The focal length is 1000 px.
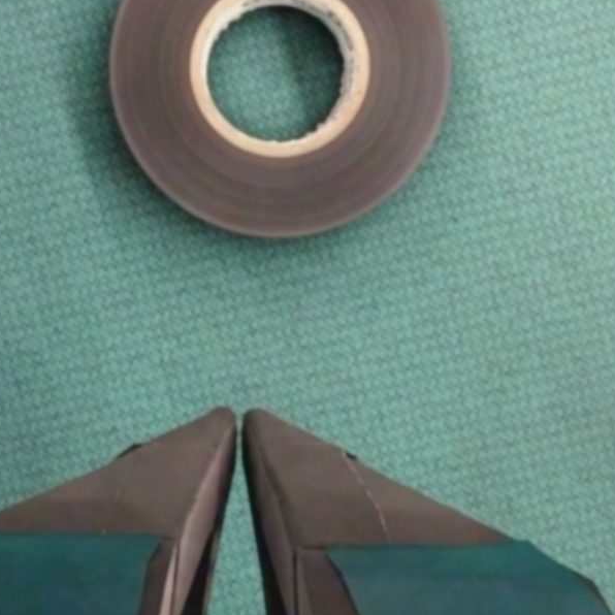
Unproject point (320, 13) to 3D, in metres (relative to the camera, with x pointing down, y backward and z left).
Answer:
(-0.064, -0.215, -0.003)

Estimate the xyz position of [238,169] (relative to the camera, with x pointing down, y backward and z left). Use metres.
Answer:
(-0.029, -0.207, 0.014)

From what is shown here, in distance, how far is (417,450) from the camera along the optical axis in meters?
0.238

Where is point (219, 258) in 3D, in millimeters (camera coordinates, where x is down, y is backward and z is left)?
(-11, -228, 20)

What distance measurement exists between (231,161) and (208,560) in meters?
0.094

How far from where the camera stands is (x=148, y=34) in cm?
20.1

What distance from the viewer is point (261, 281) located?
0.229m

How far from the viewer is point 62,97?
0.220 metres

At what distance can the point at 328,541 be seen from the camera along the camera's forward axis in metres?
0.098

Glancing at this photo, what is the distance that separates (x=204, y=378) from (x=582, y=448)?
0.291ft

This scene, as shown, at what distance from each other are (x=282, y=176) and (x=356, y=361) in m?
0.050

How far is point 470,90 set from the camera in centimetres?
22.7

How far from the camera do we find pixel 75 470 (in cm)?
23.2

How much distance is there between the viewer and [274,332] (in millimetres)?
231

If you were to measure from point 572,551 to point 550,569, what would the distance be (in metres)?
0.161

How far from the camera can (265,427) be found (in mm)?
148
